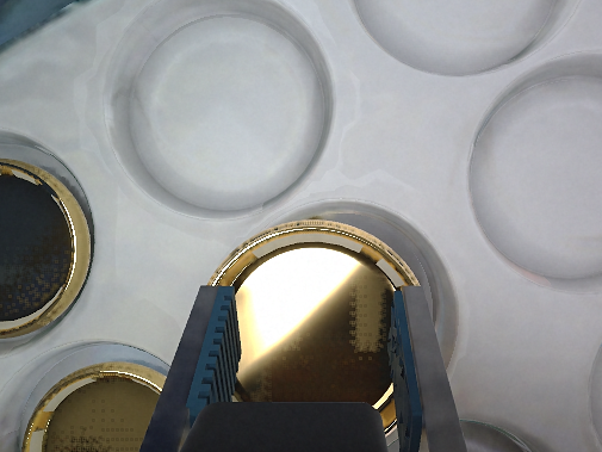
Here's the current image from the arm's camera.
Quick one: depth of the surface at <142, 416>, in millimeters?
216 mm or so.
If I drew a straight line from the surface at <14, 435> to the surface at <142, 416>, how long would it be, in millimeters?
Looks like 49 mm.
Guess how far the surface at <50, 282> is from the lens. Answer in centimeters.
It's 21.9 cm away.
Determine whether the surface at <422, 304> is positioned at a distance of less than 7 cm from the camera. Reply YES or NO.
NO
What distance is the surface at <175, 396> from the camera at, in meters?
The surface at <175, 396> sits about 0.119 m away.
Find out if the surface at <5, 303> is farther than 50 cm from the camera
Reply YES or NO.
NO
